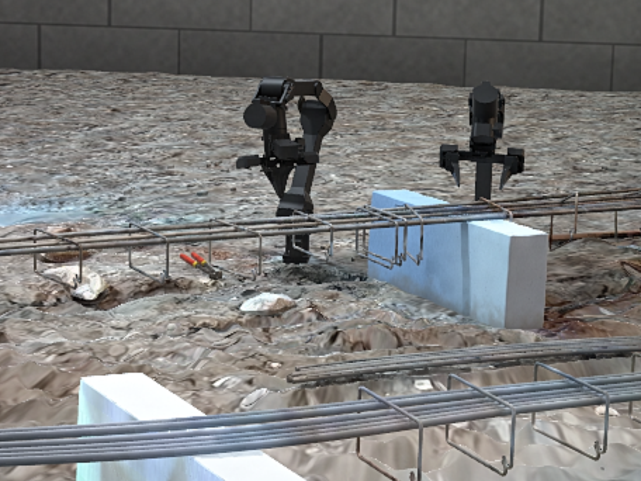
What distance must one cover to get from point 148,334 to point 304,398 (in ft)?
1.90

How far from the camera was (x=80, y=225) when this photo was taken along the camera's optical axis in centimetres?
506.1

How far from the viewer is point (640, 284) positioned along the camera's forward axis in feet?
14.92

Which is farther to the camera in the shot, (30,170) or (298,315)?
(30,170)

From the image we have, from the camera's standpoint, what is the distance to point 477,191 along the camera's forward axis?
4.62 metres

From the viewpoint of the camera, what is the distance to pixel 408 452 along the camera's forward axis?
325.9 centimetres

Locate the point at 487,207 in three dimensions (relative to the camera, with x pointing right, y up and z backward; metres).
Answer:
(0.372, 0.074, -4.360)

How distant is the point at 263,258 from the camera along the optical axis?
4.73 m

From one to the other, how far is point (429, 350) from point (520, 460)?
28.24 inches

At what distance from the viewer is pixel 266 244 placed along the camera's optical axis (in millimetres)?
4982

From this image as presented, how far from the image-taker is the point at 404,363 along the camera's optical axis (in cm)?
370.3

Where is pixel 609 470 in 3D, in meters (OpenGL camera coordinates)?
(0.471, -0.375, -3.193)

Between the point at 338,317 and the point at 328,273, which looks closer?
the point at 338,317

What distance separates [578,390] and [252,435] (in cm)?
52.7

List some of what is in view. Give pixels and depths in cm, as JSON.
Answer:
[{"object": "big white rock", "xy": [274, 304], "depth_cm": 419.0}, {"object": "red handled pliers", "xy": [198, 259], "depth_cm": 464.6}]

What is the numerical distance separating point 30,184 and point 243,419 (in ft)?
10.85

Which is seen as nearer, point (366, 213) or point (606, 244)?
point (366, 213)

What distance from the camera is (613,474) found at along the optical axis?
3.18 metres
